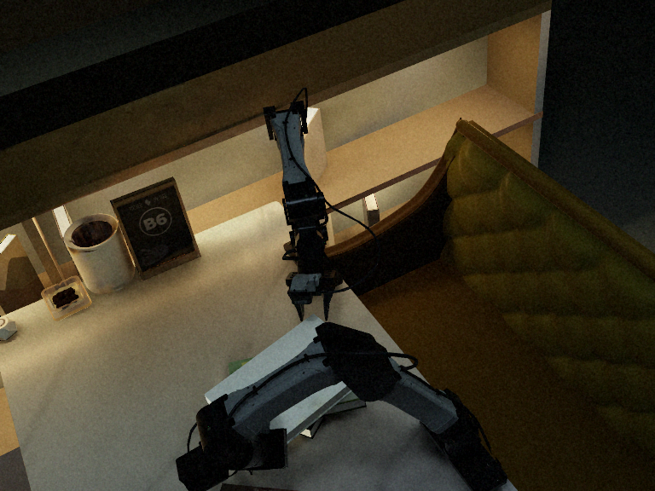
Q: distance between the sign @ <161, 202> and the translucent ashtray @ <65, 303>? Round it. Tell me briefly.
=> ~1 foot
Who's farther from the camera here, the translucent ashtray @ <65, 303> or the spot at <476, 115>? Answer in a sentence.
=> The spot at <476, 115>, it's more distant.
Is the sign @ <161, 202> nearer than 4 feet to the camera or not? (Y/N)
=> N
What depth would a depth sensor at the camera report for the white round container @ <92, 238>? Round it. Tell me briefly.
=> Roughly 6 feet from the viewpoint.
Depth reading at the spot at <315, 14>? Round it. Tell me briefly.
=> Looks like 6 feet.
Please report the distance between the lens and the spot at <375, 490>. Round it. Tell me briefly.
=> Maybe 5 feet.
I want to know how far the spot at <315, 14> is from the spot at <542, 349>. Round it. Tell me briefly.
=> About 3 feet apart.
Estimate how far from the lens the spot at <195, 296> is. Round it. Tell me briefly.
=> Looks like 6 feet.
